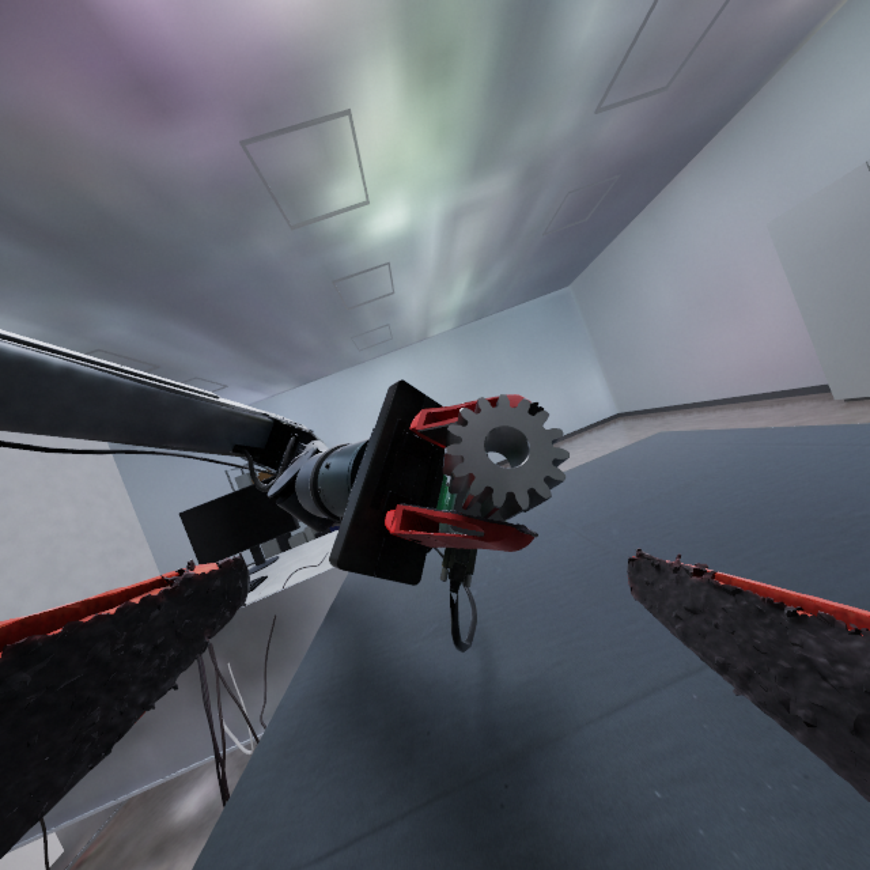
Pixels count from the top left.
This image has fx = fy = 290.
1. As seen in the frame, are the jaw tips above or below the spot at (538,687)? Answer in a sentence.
The jaw tips appear above the spot at (538,687) in the frame.
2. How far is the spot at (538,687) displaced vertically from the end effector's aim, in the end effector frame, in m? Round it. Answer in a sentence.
The up/down move of the end effector in its own frame that lines it up with the spot at (538,687) is 0.16 metres down.
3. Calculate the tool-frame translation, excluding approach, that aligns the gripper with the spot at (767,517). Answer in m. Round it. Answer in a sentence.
Move the gripper 0.37 metres to the right and 0.04 metres down.
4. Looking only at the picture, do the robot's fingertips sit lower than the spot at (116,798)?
No.
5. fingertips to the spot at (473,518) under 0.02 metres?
no
